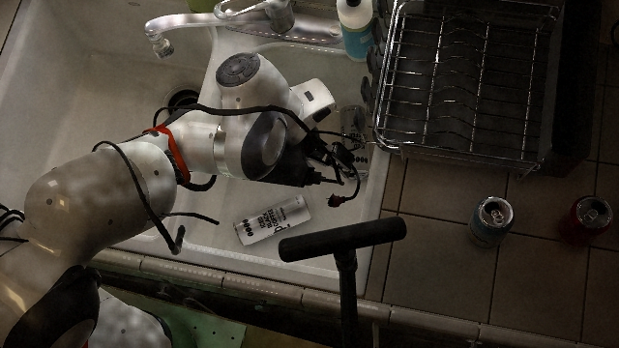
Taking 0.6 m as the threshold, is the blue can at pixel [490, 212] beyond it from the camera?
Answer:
Yes
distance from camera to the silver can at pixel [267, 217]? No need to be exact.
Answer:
Roughly 1.5 m
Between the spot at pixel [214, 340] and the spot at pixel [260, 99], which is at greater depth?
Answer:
The spot at pixel [214, 340]
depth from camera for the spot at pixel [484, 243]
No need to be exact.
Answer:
Roughly 1.2 m
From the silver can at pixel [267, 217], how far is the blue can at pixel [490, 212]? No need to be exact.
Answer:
Roughly 0.5 m
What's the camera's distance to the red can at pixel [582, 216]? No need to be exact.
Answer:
Roughly 1.1 m
